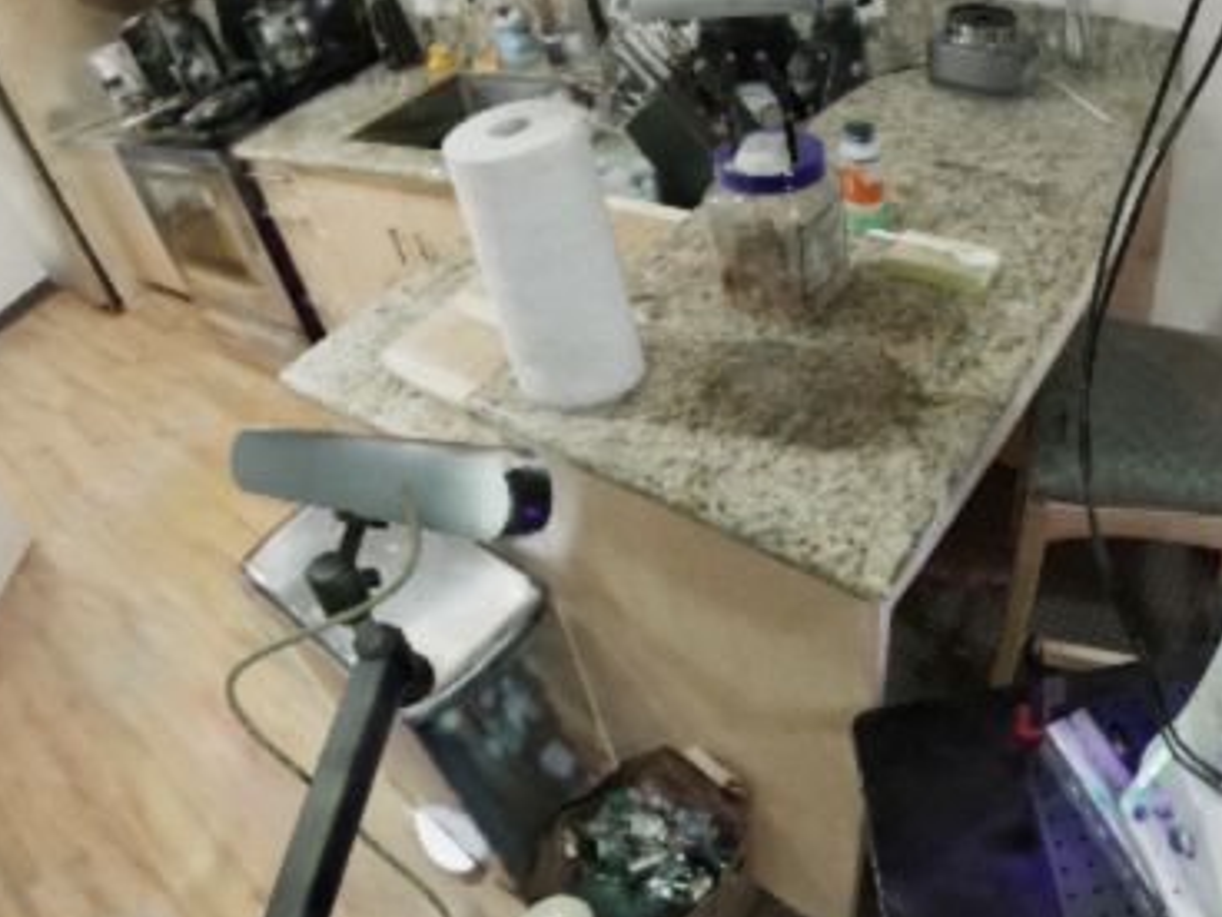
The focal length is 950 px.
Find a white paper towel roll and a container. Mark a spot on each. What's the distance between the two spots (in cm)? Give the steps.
White paper towel roll: pixel (519, 151), depth ≈ 73.2 cm
Container: pixel (795, 234), depth ≈ 84.5 cm
Difference across the image ≈ 26.9 cm
Depth difference = 84.5 - 73.2 = 11.3 cm
Straight-line distance = √(difference across the image² + depth difference²) = √(26.9² + 11.3²) = 29.2 cm
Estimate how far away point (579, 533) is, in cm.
107.9
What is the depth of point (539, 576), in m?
1.227
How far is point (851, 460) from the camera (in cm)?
79.0
